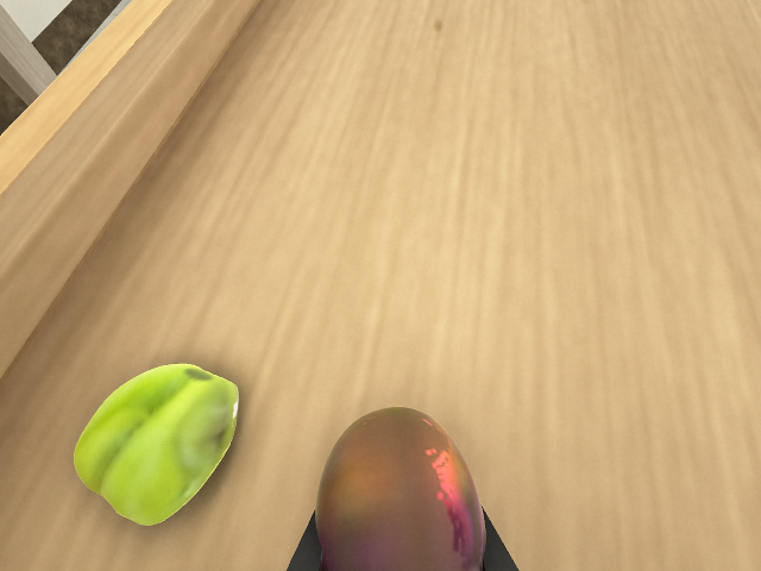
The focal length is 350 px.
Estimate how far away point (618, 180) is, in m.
0.194
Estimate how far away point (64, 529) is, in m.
0.122
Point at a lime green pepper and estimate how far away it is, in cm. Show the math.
Pixel: (184, 437)
Edge pixels: (107, 397), (210, 474)
Size in the image = √((210 - 107)² + (474 - 397)²) = 129 px
Physical size ≈ 4.3 cm
Depth = focal length × physical size / size in the image = 350 × 4.3 / 129 = 11.7 cm
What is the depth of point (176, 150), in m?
0.203
